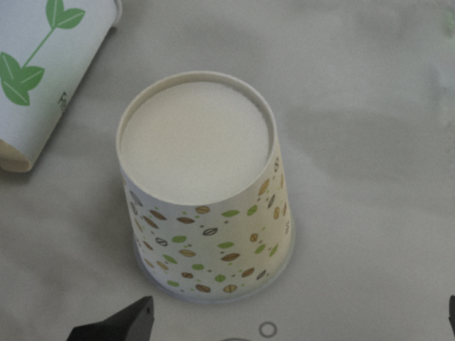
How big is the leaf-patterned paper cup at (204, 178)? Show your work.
True size ≈ 9.1 cm
Edges: (186, 72), (226, 303)
Apparent size = sqrt((226 - 186)^2 + (303 - 72)^2) = 234 px
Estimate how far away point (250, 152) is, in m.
0.263
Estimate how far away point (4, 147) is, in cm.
32.5
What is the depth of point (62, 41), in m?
0.314
